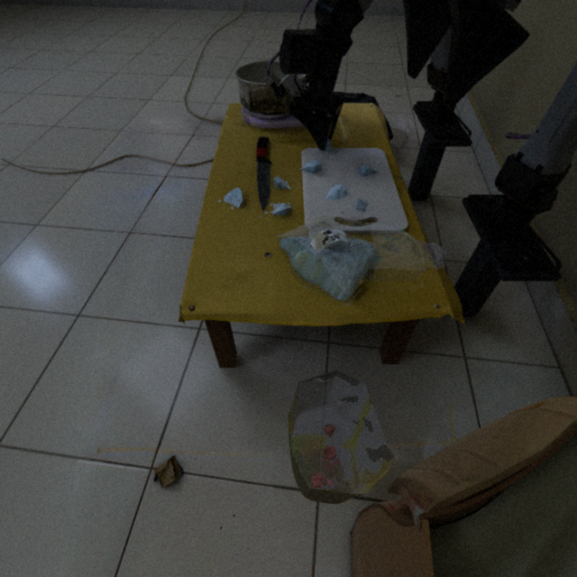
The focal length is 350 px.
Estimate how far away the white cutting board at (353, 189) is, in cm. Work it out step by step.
Actual size ≈ 20.5 cm
Edge pixels: (302, 189), (396, 189)
Size in the image = 396 − 302 = 94 px
Distance = focal length × actual size ÷ size in the image = 350 × 20.5 ÷ 94 = 76.3 cm
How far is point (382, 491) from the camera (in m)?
0.62
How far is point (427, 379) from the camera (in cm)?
75.1
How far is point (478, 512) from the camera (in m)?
0.32
